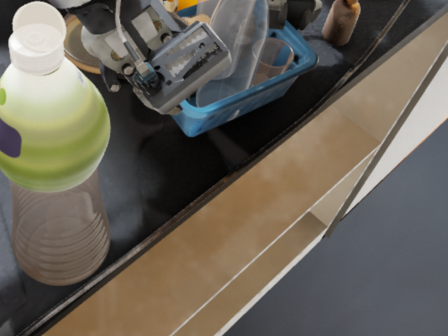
Does the brownish-pink bottle at (339, 32) measure less than 20 mm from side to side? (yes/no)
no
Could you tell me how far apart the blue plastic basket at (250, 101) and the brownish-pink bottle at (339, 32) really are in millimetres?
188
Of the brownish-pink bottle at (339, 32) and the clear bottle at (59, 202), which sits deeper in the scene?
brownish-pink bottle
